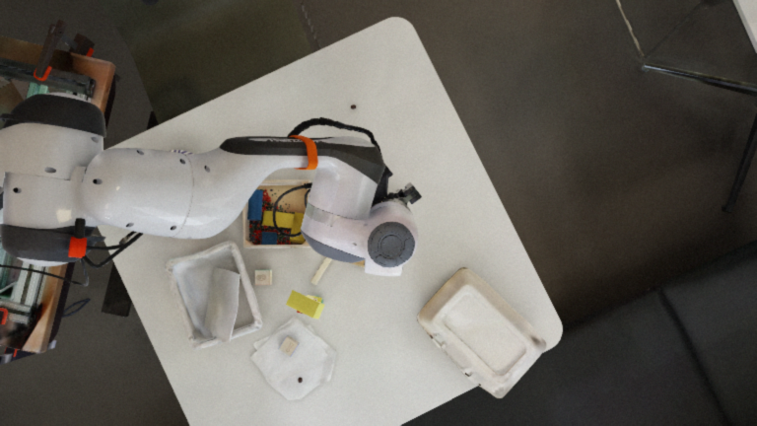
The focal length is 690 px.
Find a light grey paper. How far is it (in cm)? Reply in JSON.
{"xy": [225, 284], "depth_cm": 134.1}
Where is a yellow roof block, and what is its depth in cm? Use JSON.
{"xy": [314, 309], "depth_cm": 122.3}
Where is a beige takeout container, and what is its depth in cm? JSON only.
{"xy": [505, 357], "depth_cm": 132.8}
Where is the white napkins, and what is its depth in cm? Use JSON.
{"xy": [274, 364], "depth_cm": 137.9}
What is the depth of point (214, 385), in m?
1.376
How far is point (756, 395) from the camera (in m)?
1.673
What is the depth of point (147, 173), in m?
0.823
